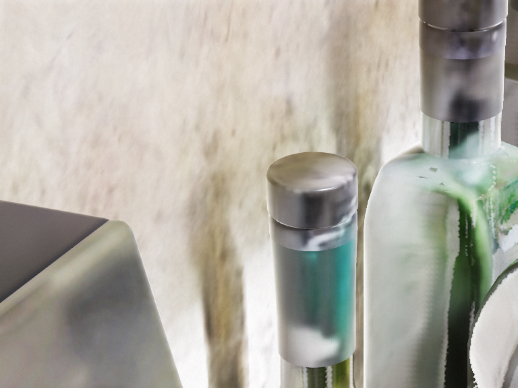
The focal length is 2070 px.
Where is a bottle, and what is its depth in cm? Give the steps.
Position in the image: (314, 294)
Edge pixels: (276, 310), (355, 310)
Size in pixels = 355 − 276 = 79 px
Real size ≈ 2.7 cm
Depth = focal length × real size ÷ size in pixels = 2070 × 2.7 ÷ 79 = 70.7 cm
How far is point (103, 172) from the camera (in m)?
0.67
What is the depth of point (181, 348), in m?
0.74
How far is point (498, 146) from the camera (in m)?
0.80
